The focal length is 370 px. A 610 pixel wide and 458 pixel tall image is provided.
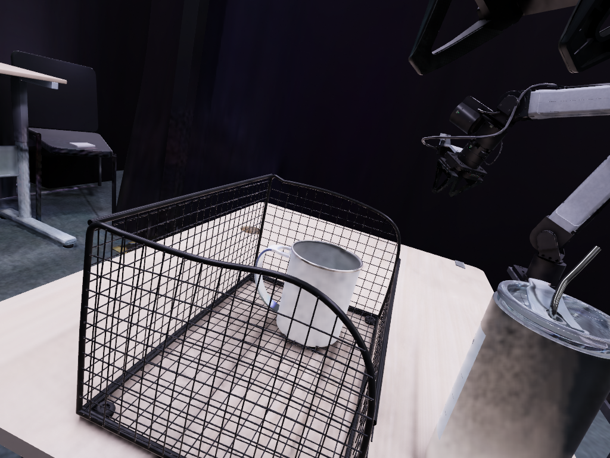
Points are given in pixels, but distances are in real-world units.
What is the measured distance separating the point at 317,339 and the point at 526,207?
58.02 inches

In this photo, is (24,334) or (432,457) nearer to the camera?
(432,457)

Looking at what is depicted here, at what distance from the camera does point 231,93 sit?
1978 millimetres

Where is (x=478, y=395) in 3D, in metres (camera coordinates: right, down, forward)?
(0.126, 0.121, 0.270)

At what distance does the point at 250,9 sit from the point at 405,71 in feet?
2.78

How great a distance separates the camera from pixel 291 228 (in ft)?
2.85

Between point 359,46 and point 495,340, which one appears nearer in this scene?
point 495,340

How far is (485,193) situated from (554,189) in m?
0.25

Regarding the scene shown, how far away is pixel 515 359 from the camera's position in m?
0.25

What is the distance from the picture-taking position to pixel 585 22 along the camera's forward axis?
0.438 ft

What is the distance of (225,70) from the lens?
76.59 inches

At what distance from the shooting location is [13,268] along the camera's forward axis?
1.53 m

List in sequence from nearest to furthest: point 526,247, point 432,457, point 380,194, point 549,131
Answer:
1. point 432,457
2. point 549,131
3. point 526,247
4. point 380,194

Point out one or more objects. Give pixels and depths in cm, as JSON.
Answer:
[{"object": "black wire mesh basket", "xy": [105, 409], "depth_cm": 26.8}]

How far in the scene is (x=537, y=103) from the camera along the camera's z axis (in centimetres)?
78.2

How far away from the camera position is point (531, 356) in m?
0.24

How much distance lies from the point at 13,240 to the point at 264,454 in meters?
1.97

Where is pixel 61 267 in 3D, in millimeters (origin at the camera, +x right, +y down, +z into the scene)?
(-1059, 167, 1616)
